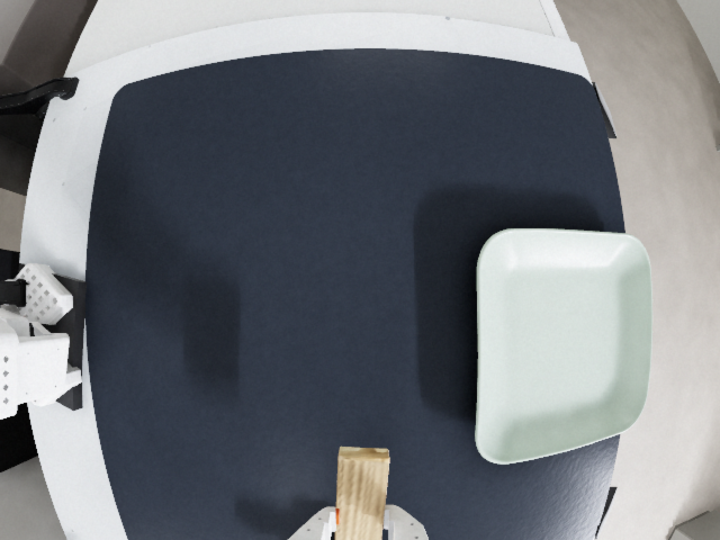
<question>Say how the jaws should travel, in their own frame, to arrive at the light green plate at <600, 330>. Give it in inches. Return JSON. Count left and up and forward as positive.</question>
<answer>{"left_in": -6.2, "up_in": 2.9, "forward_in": 2.1}</answer>
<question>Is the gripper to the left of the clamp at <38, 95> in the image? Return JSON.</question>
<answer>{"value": false}</answer>
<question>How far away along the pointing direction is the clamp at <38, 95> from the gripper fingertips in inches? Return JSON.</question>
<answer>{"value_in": 1.5}</answer>
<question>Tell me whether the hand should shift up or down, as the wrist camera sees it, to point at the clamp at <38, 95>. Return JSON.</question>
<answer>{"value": "up"}</answer>
